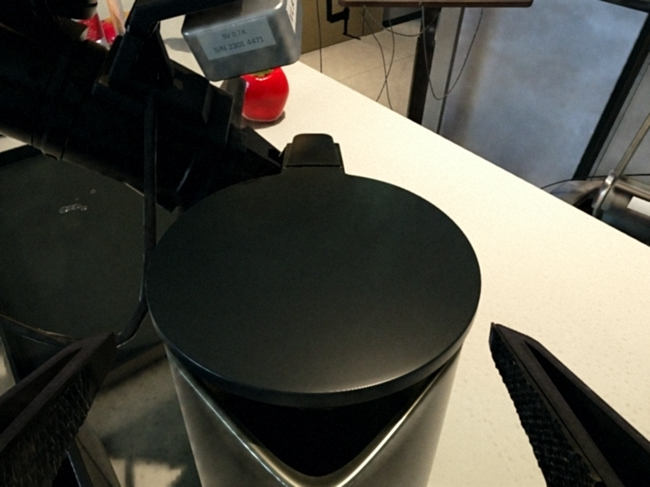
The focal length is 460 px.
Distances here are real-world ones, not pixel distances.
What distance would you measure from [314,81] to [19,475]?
26.77 inches

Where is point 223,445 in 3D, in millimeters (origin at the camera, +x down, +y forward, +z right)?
(68, 156, -34)

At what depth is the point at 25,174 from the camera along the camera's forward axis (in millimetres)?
511

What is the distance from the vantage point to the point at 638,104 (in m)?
1.45

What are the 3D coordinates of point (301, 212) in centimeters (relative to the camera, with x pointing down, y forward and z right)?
(-1.2, 18.0, -0.9)

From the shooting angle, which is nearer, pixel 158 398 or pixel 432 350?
pixel 432 350

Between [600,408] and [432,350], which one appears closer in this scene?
[600,408]

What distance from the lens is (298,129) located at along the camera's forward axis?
597mm

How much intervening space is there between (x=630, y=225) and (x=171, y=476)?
137.4 cm

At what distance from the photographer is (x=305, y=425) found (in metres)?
0.29

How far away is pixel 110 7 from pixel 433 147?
0.47 metres

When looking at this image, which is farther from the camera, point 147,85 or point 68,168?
point 68,168

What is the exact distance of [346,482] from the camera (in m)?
0.12

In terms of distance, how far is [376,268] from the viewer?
154mm

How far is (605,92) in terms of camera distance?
1.45 meters

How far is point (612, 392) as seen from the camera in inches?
13.10

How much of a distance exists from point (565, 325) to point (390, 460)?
0.28 m
